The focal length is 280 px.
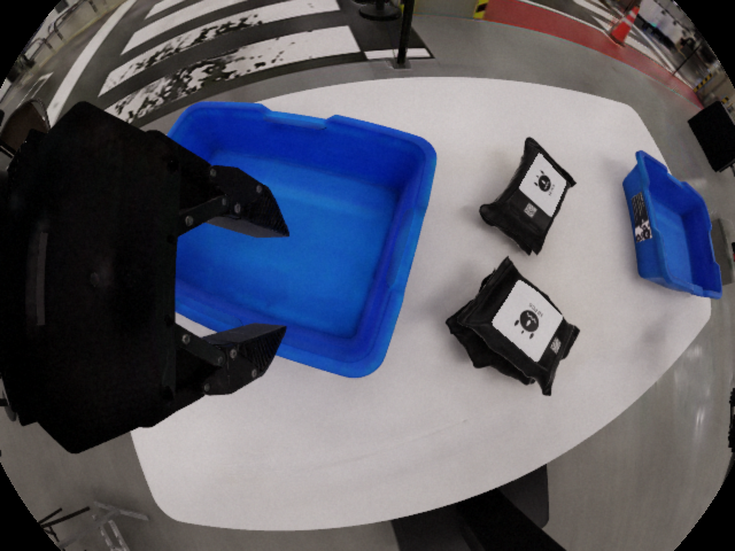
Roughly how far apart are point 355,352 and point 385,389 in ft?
0.255

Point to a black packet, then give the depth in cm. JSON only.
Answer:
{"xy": [540, 173], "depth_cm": 27.9}

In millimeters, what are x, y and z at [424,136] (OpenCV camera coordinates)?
(78, -192, 354)

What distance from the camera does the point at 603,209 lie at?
0.346 meters

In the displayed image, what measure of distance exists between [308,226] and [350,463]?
0.271m

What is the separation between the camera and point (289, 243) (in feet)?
1.022

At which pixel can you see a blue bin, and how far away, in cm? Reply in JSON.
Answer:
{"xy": [650, 200], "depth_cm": 28.0}

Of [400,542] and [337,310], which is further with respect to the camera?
[400,542]

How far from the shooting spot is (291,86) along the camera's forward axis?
4.245ft

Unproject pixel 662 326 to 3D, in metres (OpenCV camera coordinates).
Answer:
(0.529, 0.092, 0.307)

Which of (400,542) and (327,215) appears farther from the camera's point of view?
(400,542)

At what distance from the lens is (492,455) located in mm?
268

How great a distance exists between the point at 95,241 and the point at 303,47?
2.016 metres

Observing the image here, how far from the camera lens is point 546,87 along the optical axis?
404mm

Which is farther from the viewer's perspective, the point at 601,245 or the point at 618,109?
the point at 618,109

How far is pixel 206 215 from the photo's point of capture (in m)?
0.099

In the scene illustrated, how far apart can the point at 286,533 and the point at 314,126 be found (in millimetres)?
1410

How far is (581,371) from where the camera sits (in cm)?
29.1

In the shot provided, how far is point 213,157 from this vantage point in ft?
1.100
